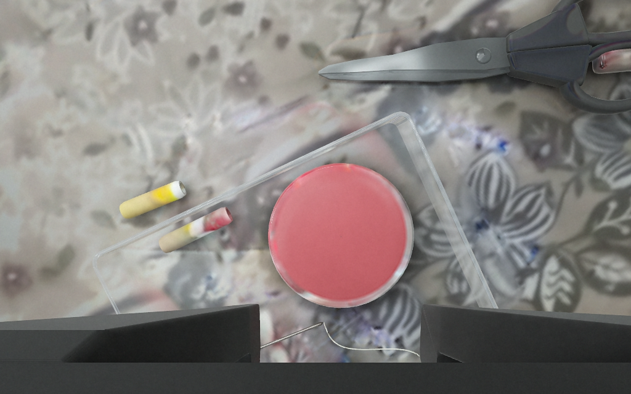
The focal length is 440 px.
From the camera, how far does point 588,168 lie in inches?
5.80

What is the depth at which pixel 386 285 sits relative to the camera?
0.14 meters

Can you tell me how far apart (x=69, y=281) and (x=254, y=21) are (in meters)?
0.11

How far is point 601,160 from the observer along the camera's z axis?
0.483 feet

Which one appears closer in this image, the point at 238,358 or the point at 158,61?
the point at 238,358

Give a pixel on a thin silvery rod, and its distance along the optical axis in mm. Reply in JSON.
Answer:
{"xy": [262, 346], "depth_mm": 147}

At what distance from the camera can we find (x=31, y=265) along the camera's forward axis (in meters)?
0.15

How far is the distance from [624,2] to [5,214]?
22.0cm

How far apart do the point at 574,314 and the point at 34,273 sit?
0.16m

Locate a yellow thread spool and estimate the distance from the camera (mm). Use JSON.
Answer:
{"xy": [160, 198], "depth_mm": 142}

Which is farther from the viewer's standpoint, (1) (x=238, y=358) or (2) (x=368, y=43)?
(2) (x=368, y=43)

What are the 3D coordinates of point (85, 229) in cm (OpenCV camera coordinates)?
(-7.9, 1.1, 14.9)

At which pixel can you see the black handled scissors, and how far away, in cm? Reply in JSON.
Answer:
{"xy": [548, 39], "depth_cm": 13.7}

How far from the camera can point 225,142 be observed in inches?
5.81

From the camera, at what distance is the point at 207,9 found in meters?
0.14

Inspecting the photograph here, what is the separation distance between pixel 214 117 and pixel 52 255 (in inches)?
2.89

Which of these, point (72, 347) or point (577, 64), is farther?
point (577, 64)

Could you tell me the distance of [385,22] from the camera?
145 mm

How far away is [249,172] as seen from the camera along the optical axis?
148 millimetres

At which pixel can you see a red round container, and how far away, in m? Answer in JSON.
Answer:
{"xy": [368, 231], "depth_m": 0.141}

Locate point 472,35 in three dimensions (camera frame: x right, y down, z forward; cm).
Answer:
(5.2, -5.4, 14.5)
